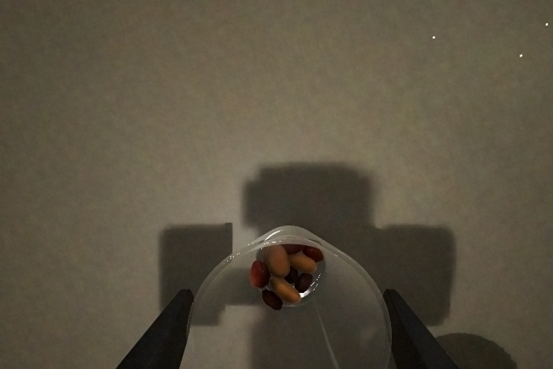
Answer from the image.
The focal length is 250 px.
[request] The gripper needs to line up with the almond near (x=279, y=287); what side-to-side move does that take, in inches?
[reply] 0.2 inches to the left.
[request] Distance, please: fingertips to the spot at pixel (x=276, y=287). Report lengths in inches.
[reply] 1.5 inches.
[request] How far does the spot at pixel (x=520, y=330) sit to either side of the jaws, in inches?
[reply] 6.4 inches to the right.
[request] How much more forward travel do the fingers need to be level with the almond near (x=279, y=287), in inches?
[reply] 0.8 inches.
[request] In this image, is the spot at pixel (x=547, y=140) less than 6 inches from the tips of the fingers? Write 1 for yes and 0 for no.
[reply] 0
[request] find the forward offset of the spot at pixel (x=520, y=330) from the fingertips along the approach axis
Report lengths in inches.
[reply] 0.7 inches.
